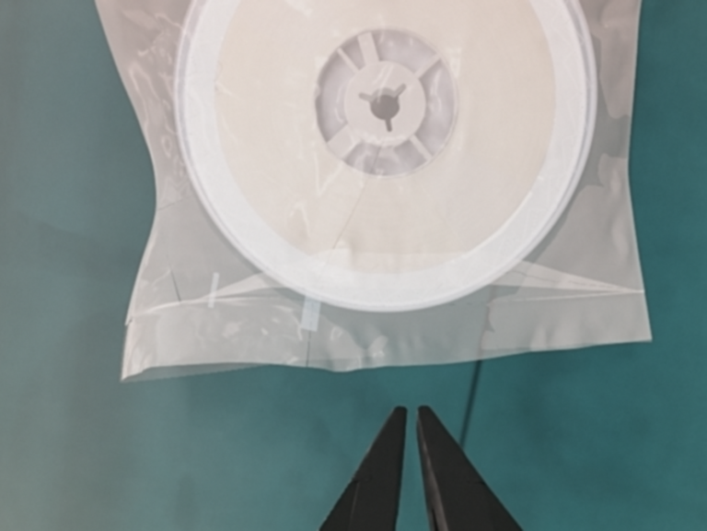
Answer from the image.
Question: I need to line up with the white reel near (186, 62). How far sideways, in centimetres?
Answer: For the white reel near (186, 62): 9.1 cm left.

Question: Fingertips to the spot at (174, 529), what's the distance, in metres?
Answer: 0.173 m in a straight line.

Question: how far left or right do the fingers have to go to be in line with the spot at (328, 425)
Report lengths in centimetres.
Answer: 3.5 cm left, more or less.

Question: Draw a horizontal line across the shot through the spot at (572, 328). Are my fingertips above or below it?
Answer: In the shot, the fingertips are below the spot at (572, 328).

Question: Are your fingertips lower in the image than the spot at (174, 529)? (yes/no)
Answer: No.

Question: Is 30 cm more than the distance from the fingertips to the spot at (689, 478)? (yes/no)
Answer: Yes.

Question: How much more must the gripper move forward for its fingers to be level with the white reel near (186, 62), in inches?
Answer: The white reel near (186, 62): 4.8 in.

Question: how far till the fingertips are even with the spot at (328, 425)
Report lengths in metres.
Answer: Estimated 0.054 m.

